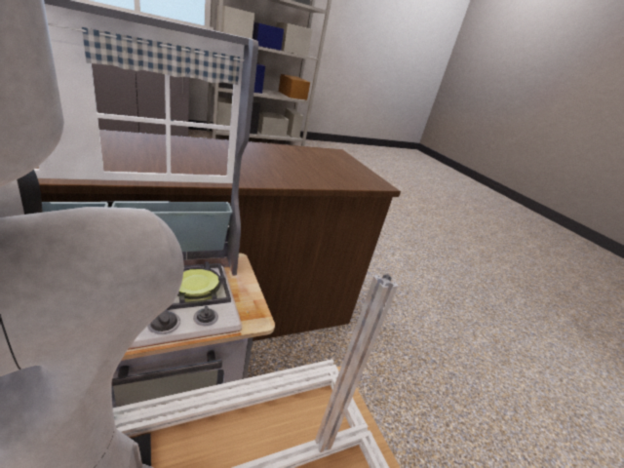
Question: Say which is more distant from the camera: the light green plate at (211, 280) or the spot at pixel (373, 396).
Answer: The spot at pixel (373, 396).

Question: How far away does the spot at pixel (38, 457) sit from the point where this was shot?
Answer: 0.266m.

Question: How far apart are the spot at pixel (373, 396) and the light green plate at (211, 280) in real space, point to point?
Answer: 0.829m.

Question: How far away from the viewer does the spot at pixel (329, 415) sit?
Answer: 0.477m.

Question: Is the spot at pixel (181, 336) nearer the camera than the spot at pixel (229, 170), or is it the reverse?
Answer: The spot at pixel (181, 336).

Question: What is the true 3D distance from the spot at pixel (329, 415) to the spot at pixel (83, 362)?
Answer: 0.340m.

